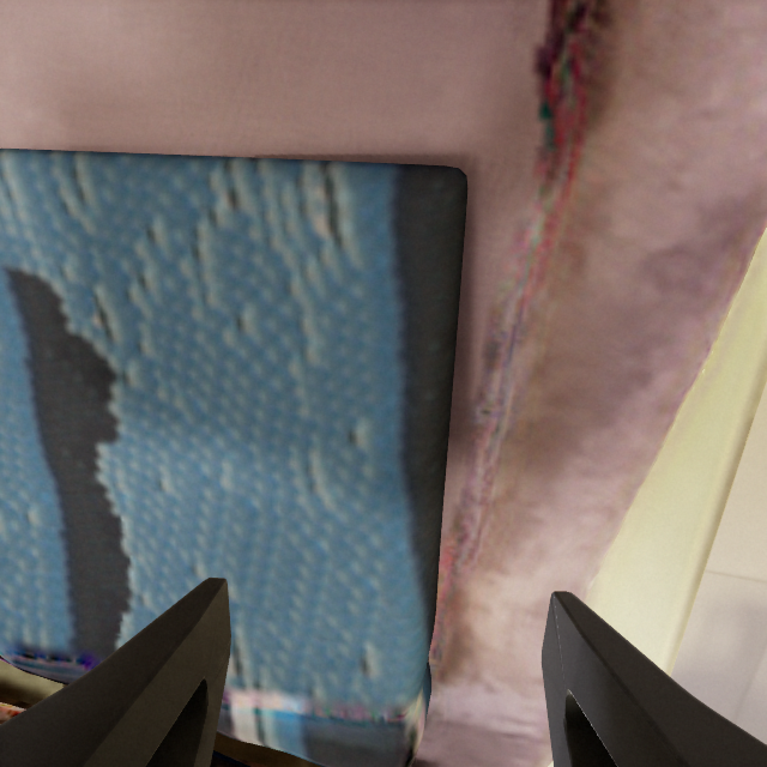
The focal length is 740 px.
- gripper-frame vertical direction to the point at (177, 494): Down
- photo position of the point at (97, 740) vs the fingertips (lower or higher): Lower
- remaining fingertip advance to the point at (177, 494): 6.5 centimeters
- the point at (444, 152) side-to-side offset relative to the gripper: Right by 1.0 centimeters
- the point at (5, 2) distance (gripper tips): 14.5 centimeters
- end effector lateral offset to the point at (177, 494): Left by 5.3 centimeters
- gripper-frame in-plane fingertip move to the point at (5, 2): Left by 8.1 centimeters, up by 8.8 centimeters
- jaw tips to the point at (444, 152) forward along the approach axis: 6.4 centimeters
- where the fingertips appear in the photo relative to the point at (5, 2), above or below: Below
